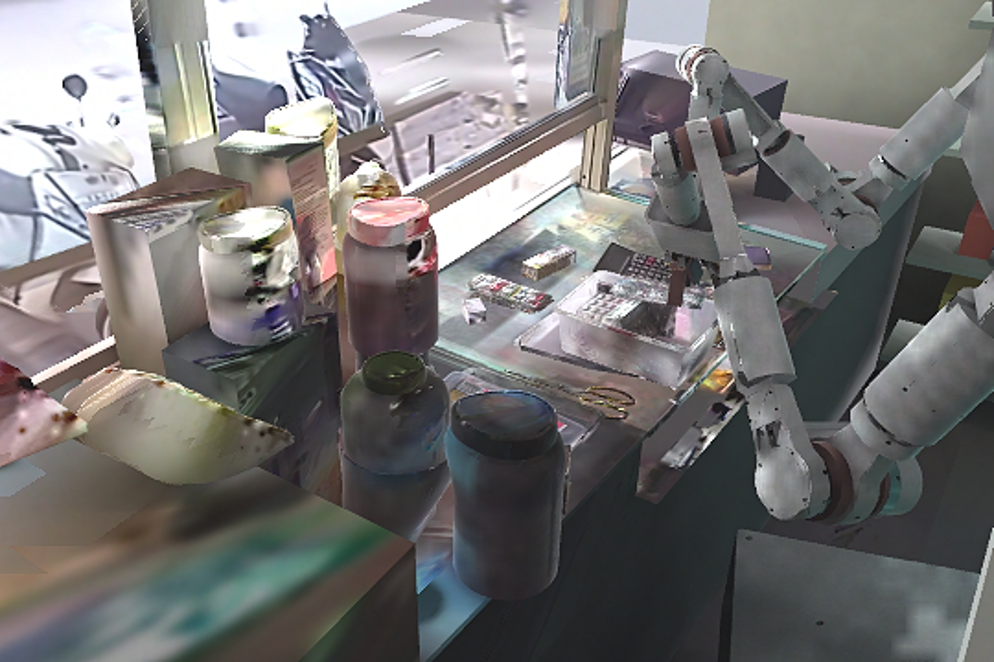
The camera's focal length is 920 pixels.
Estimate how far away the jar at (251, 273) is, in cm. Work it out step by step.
Physical size ≈ 14.9 cm
Edges: (242, 209), (261, 343)
Size in pixels = sqrt((261 - 242)^2 + (343 - 209)^2) = 135 px
Depth = focal length * physical size / size in pixels = 920 * 14.9 / 135 = 101.5 cm
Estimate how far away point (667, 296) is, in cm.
134.4
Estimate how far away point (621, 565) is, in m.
1.427
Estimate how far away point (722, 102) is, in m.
1.267
